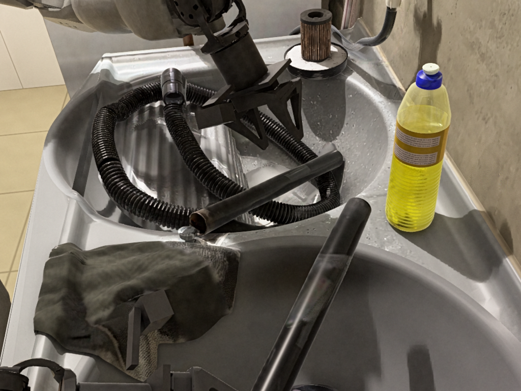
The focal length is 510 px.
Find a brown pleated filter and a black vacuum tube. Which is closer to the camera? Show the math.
Brown pleated filter: pixel (315, 65), depth ≈ 101.4 cm
Black vacuum tube: pixel (286, 183), depth ≈ 86.4 cm
Comparison: 86.4 < 101.4
Closer: black vacuum tube
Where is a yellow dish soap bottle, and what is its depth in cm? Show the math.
Pixel: (414, 135)
Endpoints: (392, 153), (443, 160)
Size in the image = √((443 − 392)² + (160 − 153)²) = 51 px
True size ≈ 6.0 cm
Distance from the camera = focal length × true size ÷ size in the image = 510 × 6.0 ÷ 51 = 60.0 cm
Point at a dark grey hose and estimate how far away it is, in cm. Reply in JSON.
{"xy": [375, 41], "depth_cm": 85.1}
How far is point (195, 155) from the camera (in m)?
0.884
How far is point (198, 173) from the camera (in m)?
0.873
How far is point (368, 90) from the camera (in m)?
0.978
